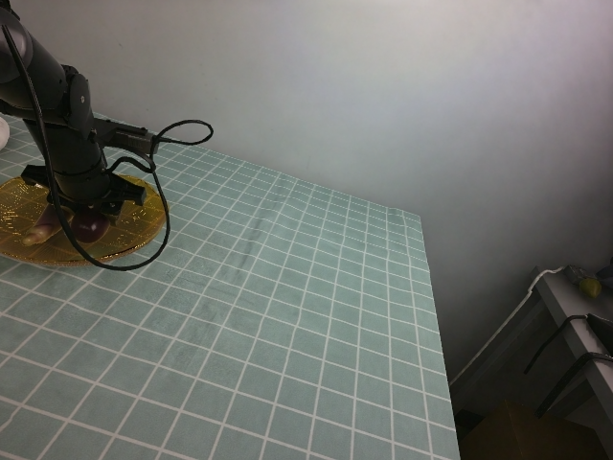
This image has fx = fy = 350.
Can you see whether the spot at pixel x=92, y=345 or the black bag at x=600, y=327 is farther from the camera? the black bag at x=600, y=327
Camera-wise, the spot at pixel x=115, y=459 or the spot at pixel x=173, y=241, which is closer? the spot at pixel x=115, y=459
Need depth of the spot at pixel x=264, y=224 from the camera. approximately 27.0 inches
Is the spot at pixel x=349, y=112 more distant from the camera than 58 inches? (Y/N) N
